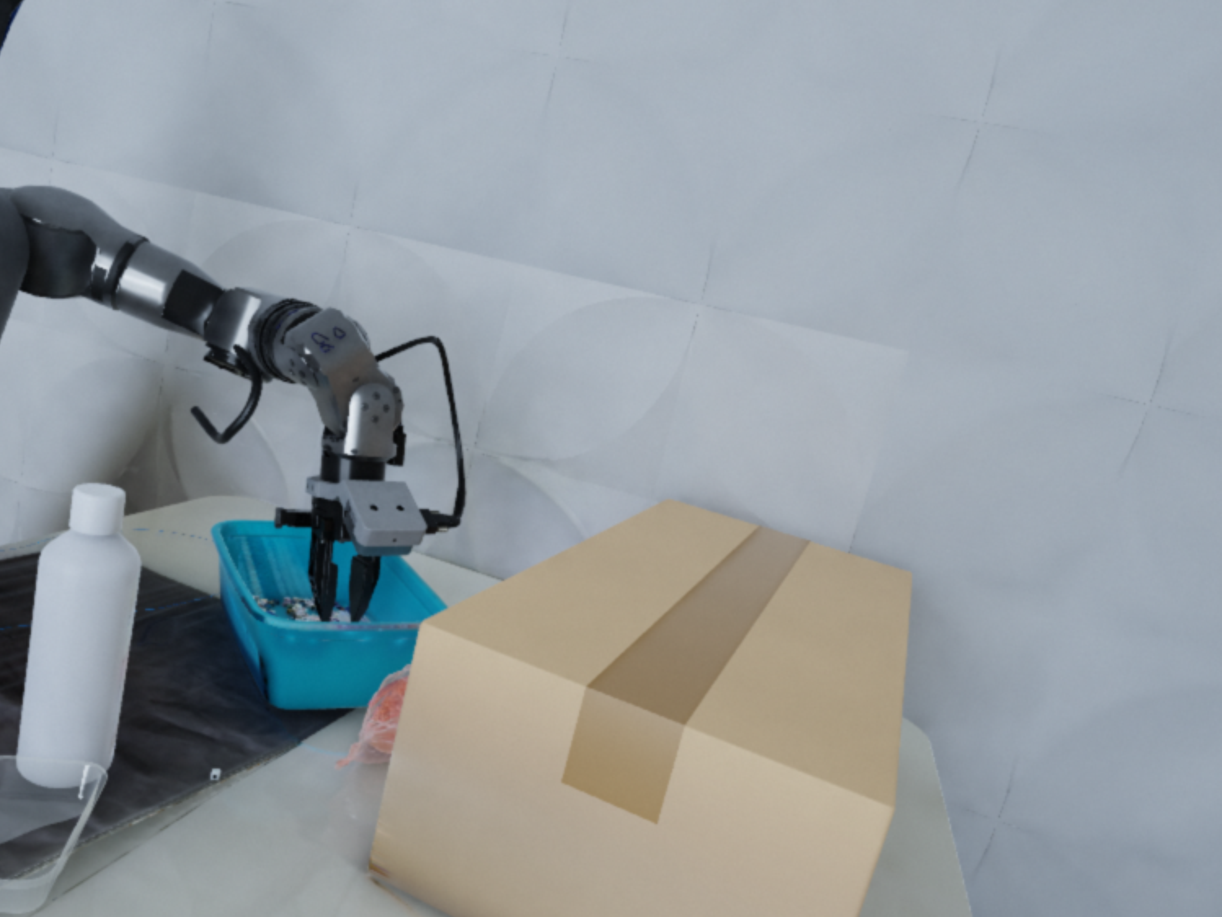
Prompt: Quick question, how long is the tall white bottle near (85,712) in centimetres?
Response: 12.3

Prompt: Could you estimate how far the cardboard box is from the camera in centimetres?
Response: 43.2

Prompt: I'd like the distance from the camera to the tall white bottle near (85,712). Give it in centimetres.
Response: 48.5

